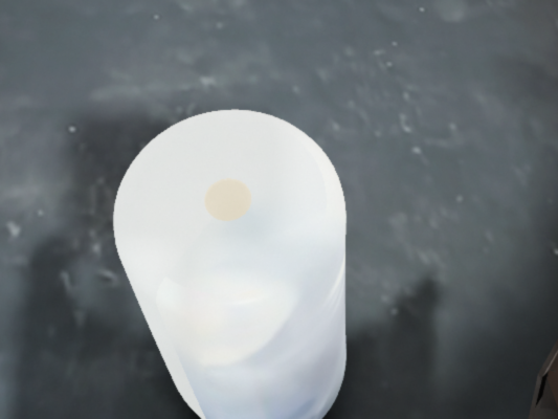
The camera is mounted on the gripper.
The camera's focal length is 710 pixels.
The spot at (557,258) vs the white cylinder at pixel (262,206): is the first one farther from the camera?
A) No B) Yes
B
What is the true 3D distance from the white cylinder at pixel (262,206) to the spot at (428,100)?
A) 22.0 centimetres B) 13.4 centimetres
B
So how far away from us is the spot at (407,168) in this picture?
A) 14.4 centimetres B) 7.7 centimetres C) 27.0 centimetres
C
what is distance of the spot at (36,3) to the camera
A) 15.5 centimetres B) 30.7 centimetres C) 7.8 centimetres D) 3.9 centimetres
B
